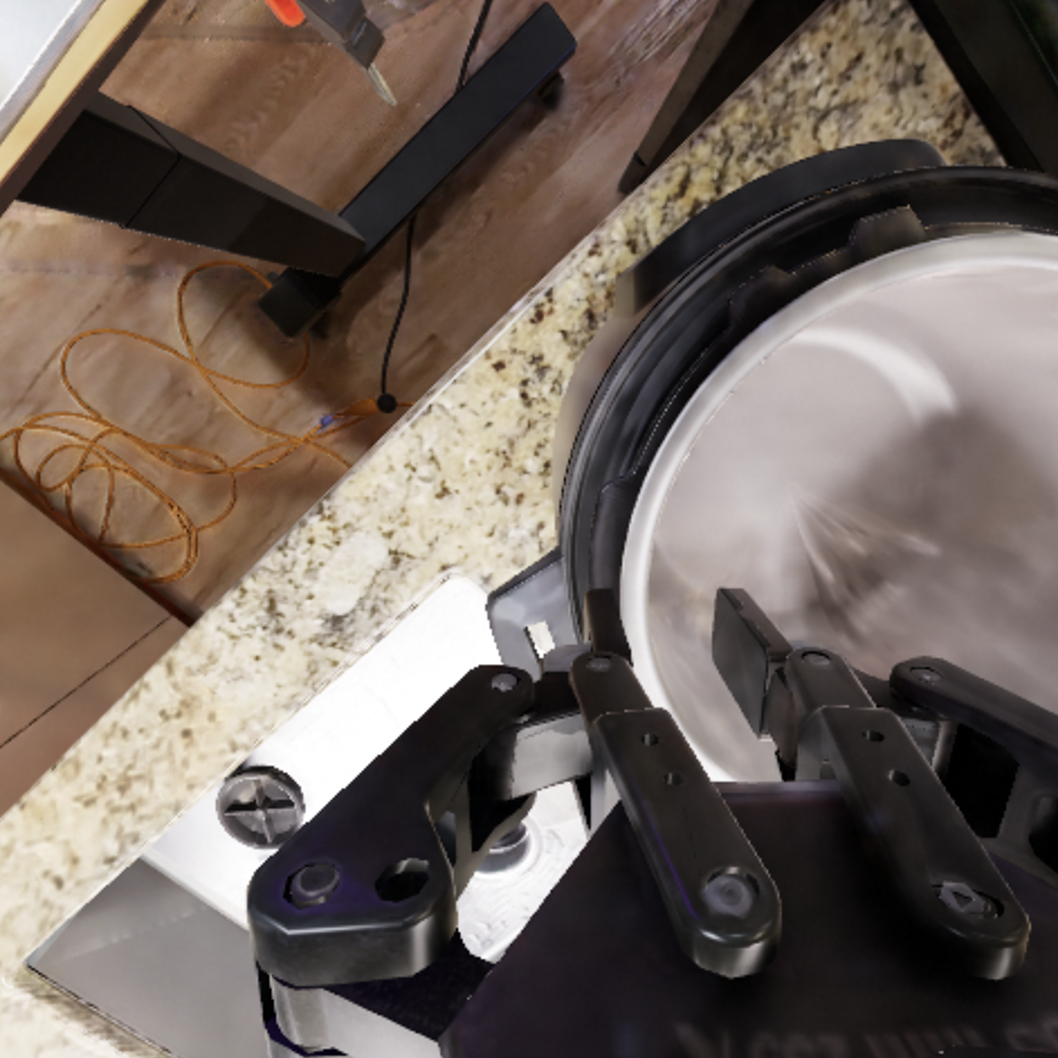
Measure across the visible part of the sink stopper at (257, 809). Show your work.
Physical size ≈ 8.6 cm
Endpoints: (231, 836), (291, 776)
Size in pixels = √((291 − 231)² + (836 − 776)²) = 85 px
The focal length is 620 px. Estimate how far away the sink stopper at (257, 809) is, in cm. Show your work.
Depth = focal length × physical size / size in pixels = 620 × 8.6 / 85 = 62.7 cm
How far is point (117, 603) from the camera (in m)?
1.12
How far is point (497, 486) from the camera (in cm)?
39.5
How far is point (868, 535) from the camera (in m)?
0.33
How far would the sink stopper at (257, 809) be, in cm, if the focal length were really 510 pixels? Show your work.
Depth = focal length × physical size / size in pixels = 510 × 8.6 / 85 = 51.6 cm
